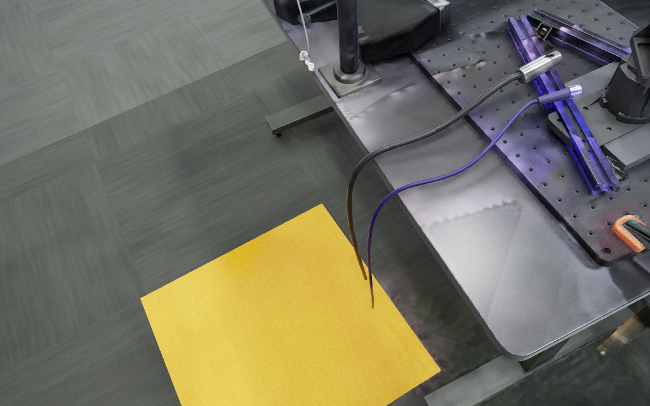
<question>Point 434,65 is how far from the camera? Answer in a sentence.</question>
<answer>That's 0.73 m.</answer>
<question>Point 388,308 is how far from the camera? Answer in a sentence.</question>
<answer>That's 1.39 m.</answer>
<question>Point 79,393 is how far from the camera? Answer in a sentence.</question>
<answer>That's 1.34 m.</answer>
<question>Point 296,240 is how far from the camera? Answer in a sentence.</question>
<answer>That's 1.54 m.</answer>
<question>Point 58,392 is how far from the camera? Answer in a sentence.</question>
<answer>That's 1.35 m.</answer>
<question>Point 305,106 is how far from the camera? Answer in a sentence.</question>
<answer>That's 1.74 m.</answer>
